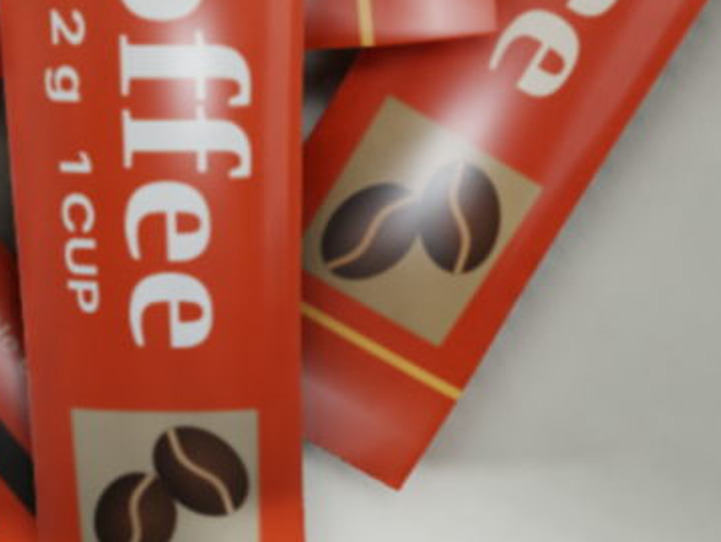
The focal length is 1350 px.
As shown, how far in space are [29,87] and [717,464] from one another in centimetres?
7.4

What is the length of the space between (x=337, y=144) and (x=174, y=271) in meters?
0.019

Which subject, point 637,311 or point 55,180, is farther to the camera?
point 637,311

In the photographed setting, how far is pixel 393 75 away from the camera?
11.7cm

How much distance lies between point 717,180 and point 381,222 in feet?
0.103

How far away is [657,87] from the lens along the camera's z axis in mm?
124

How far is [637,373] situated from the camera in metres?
0.129

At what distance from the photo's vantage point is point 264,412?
115 mm

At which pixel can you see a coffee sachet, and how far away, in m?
(194, 168), 0.107 m

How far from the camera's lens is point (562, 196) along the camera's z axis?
4.75 inches

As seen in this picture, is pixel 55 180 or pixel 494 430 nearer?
pixel 55 180

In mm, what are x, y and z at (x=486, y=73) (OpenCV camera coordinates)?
(11, -17, 117)

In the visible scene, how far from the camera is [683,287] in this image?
0.128m

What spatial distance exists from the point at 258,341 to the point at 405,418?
1.9 centimetres

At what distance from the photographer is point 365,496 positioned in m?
0.130

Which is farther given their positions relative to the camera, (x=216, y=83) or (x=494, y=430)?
(x=494, y=430)

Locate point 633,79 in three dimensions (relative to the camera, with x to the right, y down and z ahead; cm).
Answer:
(2.3, -1.6, 11.9)

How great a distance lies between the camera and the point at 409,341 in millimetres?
123
